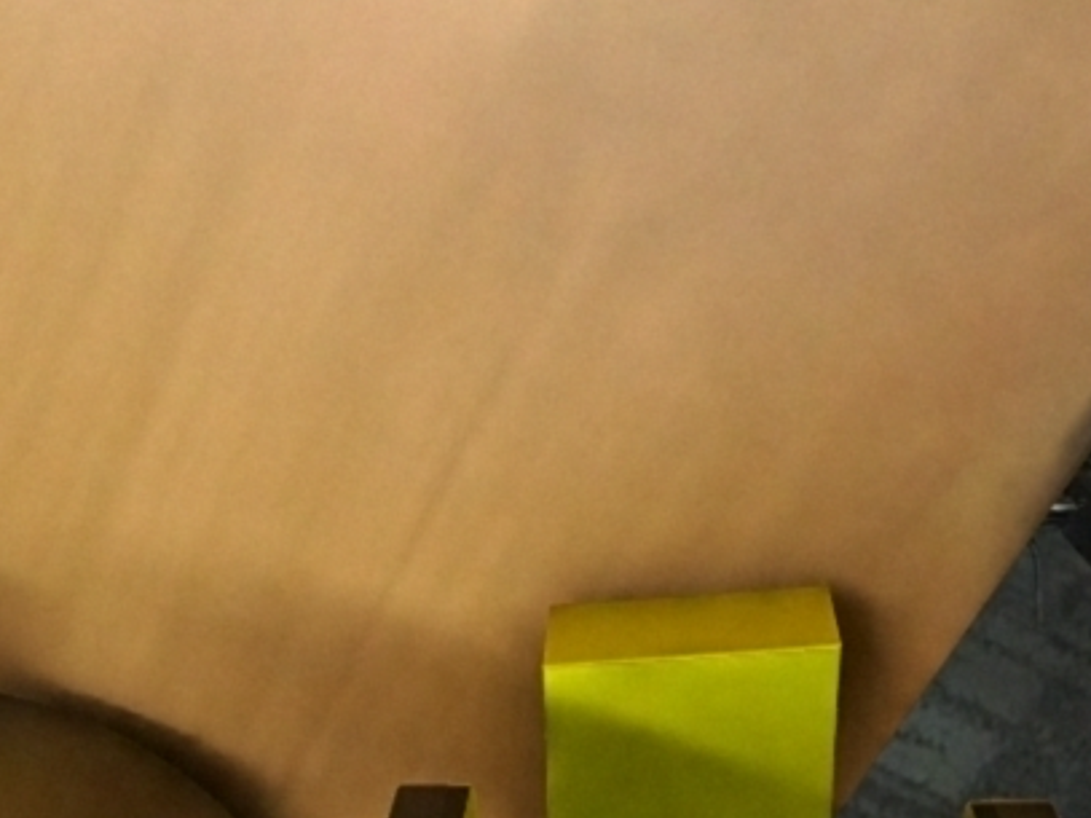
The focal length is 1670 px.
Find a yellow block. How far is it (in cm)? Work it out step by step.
Location: (714, 704)
Edges: (546, 746), (835, 726)
Apparent size = √((835 - 546)² + (746 - 726)²) = 290 px
Actual size ≈ 2.9 cm
Depth = focal length · actual size / apparent size = 1670 · 2.9 / 290 = 16.7 cm
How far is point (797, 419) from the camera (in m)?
0.168
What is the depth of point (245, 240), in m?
0.159
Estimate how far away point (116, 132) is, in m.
0.155
